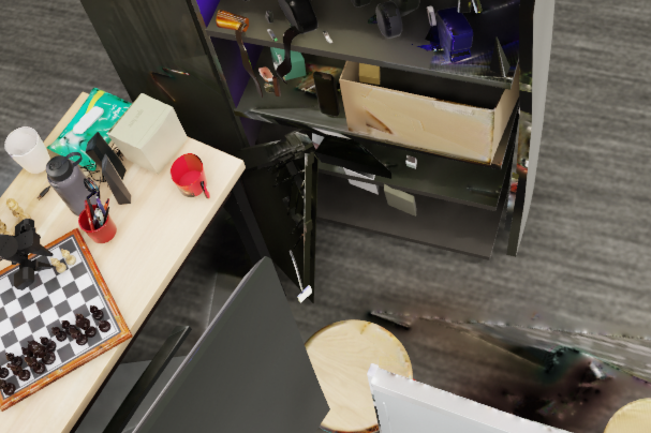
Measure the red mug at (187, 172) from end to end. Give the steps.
Physical size ≈ 11.8 cm
Endpoints: (183, 155), (193, 196)
Size in pixels = √((193 - 183)² + (196 - 155)²) = 42 px
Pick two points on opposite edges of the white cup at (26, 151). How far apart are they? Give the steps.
Physical size ≈ 9.5 cm
Endpoints: (17, 162), (40, 138)
Size in pixels = √((40 - 17)² + (162 - 138)²) = 33 px
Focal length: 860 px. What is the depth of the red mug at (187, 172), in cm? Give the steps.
Depth = focal length × physical size / size in pixels = 860 × 11.8 / 42 = 241.6 cm
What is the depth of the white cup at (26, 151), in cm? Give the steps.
Depth = focal length × physical size / size in pixels = 860 × 9.5 / 33 = 247.6 cm
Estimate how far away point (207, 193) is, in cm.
235.7
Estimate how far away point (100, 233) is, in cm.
232.6
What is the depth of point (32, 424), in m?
2.168
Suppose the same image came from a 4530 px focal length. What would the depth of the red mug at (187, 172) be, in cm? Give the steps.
Depth = focal length × physical size / size in pixels = 4530 × 11.8 / 42 = 1272.7 cm
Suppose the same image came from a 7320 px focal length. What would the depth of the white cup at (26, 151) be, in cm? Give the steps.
Depth = focal length × physical size / size in pixels = 7320 × 9.5 / 33 = 2107.3 cm
